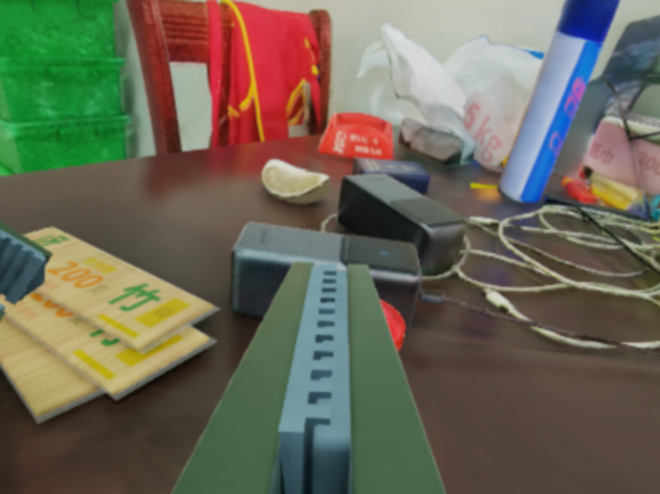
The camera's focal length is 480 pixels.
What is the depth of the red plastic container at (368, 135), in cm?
69.3
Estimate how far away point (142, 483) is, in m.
0.22
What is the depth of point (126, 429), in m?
0.24
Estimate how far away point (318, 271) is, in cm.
7.6
